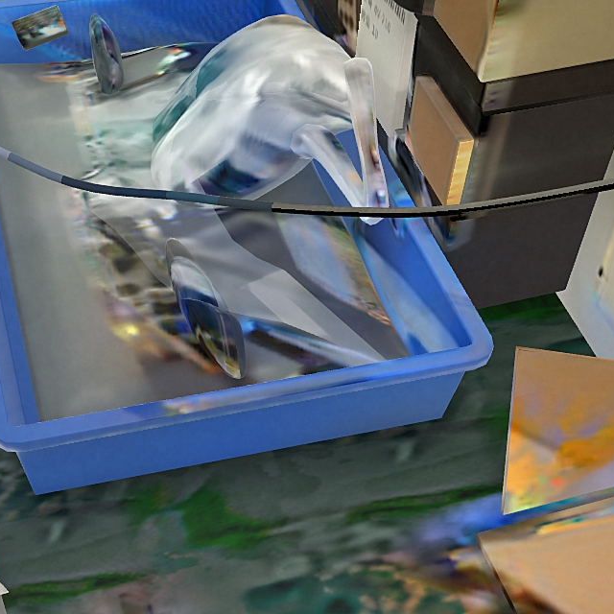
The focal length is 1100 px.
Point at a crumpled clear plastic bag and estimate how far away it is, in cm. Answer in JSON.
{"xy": [247, 116], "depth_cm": 74.2}
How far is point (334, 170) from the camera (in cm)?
71.7
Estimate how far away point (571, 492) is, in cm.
64.4
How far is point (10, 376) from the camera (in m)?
0.674
